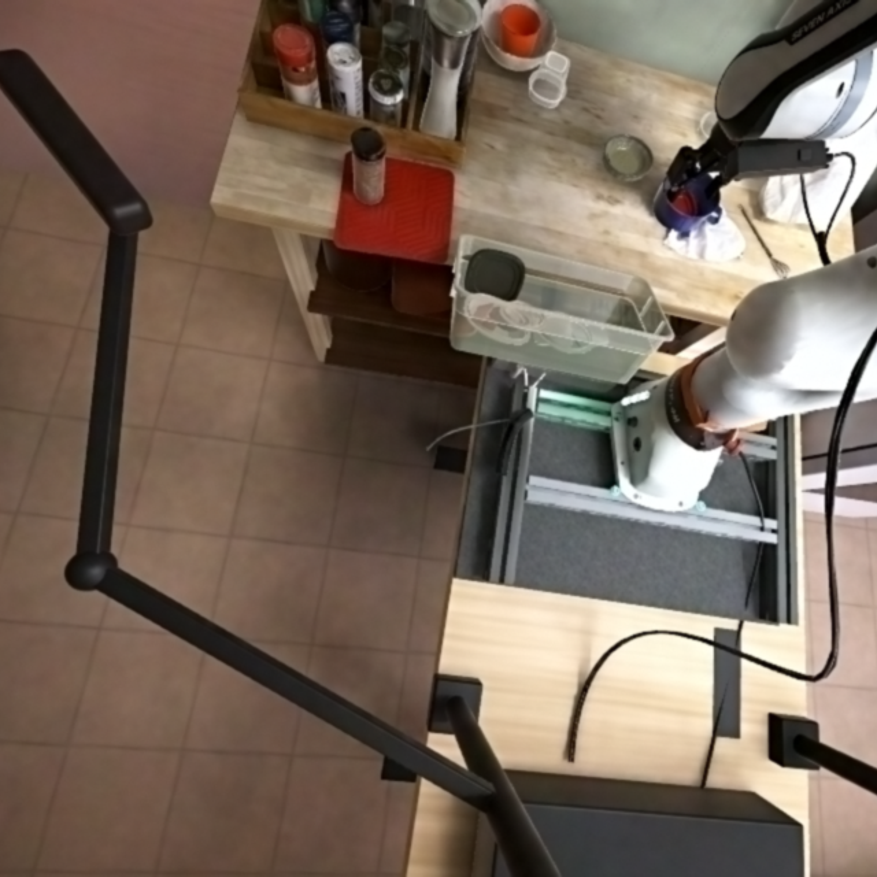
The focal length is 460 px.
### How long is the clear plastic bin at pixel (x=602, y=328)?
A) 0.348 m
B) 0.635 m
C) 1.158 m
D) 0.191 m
A

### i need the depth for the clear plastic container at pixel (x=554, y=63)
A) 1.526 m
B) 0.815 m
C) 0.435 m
B

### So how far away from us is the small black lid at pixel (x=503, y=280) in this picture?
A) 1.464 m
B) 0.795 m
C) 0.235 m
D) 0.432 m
B

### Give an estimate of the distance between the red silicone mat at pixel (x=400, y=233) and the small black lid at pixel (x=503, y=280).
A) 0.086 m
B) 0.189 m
B

